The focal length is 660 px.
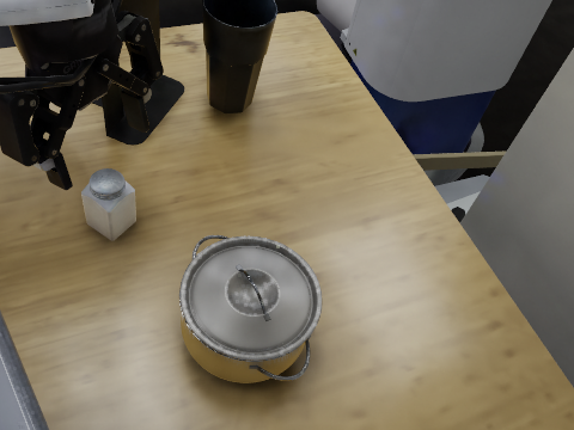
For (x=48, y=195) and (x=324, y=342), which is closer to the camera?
(x=324, y=342)

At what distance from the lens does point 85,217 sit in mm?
647

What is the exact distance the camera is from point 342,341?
0.609 meters

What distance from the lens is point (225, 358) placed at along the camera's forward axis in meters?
0.531

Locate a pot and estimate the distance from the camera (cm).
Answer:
[250, 370], 54.2 cm

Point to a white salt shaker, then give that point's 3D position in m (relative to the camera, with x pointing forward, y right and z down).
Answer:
(113, 210), at (0.596, -0.156, -0.004)

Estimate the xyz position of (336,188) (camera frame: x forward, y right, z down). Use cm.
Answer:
(72.4, 5.5, -3.0)

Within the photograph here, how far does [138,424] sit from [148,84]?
287 millimetres

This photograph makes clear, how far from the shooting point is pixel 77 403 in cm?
53.6

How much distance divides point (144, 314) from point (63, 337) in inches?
2.73

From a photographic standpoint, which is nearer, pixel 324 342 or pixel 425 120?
pixel 324 342

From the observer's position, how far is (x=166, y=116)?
0.749m

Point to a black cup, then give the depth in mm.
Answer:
(232, 83), 724 mm

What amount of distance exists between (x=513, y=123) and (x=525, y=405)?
169.3 cm

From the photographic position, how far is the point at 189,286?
55.6cm

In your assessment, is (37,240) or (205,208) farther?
(205,208)

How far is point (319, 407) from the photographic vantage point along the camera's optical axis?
0.566 metres

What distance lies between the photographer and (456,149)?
1.443 metres

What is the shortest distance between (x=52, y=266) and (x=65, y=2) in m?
0.292

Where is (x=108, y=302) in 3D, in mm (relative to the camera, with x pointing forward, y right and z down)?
(595, -160, 79)
